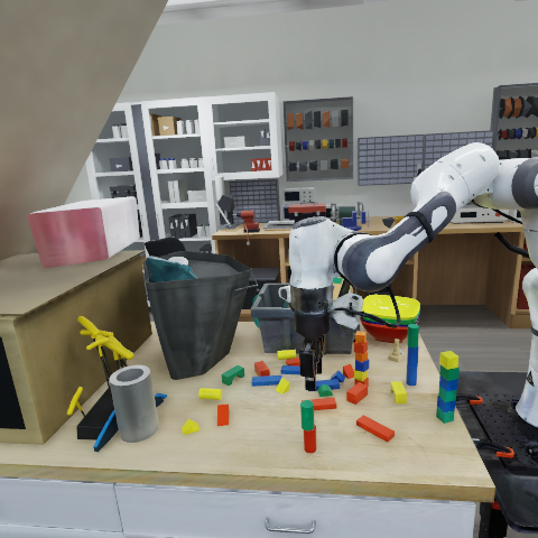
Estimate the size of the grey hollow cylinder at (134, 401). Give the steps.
Physical span ≈ 18.2 cm
Edge pixels: (128, 366), (142, 441)
Apparent span = √((142 − 128)² + (441 − 366)²) = 76 px
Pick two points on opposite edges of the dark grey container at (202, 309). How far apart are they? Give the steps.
Physical span ≈ 29.2 cm
Edge pixels: (154, 322), (244, 299)
Apparent span = √((244 − 154)² + (322 − 299)²) = 93 px
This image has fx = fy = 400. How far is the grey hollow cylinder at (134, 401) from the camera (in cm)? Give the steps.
Distance from the camera = focal length × physical span ÷ apparent span = 400 × 18.2 ÷ 76 = 95.8 cm
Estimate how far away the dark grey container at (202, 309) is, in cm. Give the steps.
Distance from the camera = focal length × physical span ÷ apparent span = 400 × 29.2 ÷ 93 = 125.6 cm
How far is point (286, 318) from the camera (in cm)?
130.2
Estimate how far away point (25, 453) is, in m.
0.946
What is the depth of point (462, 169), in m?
0.792
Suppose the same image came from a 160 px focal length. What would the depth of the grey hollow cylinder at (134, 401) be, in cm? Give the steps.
Distance from the camera = focal length × physical span ÷ apparent span = 160 × 18.2 ÷ 76 = 38.3 cm
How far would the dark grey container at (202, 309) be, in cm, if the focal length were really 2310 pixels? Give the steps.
Distance from the camera = focal length × physical span ÷ apparent span = 2310 × 29.2 ÷ 93 = 725.3 cm
